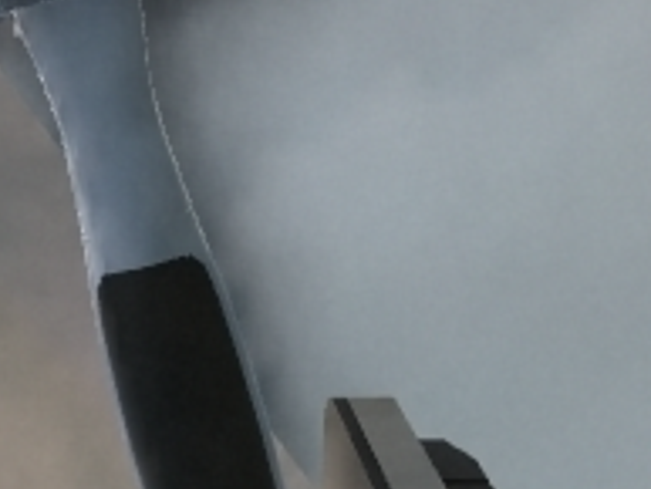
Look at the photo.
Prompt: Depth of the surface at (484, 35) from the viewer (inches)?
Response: approximately 10.2 inches

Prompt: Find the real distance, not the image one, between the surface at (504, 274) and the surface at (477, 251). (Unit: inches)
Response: approximately 0.3 inches

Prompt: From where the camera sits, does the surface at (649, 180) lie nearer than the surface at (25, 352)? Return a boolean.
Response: true

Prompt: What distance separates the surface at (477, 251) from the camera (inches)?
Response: approximately 10.6 inches

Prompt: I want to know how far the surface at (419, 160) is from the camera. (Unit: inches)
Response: approximately 10.4 inches

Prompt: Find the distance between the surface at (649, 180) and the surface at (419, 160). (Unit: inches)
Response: approximately 1.6 inches

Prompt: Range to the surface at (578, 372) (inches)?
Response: approximately 11.0 inches

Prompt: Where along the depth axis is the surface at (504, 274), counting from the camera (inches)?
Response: approximately 10.7 inches

